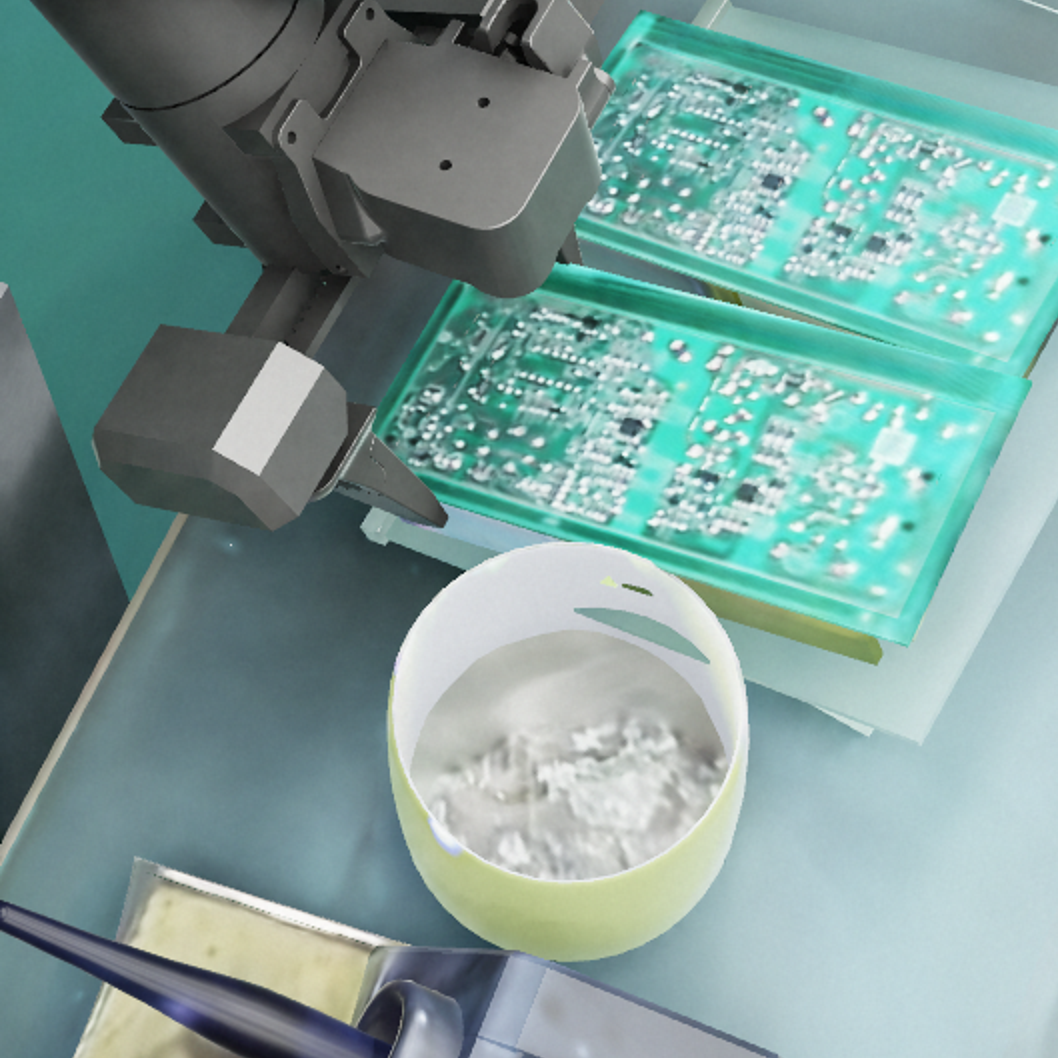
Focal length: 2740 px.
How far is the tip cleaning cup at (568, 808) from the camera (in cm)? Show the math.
Actual size: about 11.5 cm
Opposite edges: (568, 542), (568, 962)
Size in the image = 962 - 542 = 420 px
Depth = focal length * actual size / size in the image = 2740 * 11.5 / 420 = 75.0 cm
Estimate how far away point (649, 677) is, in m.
0.797
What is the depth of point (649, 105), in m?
0.844
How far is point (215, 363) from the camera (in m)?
0.690
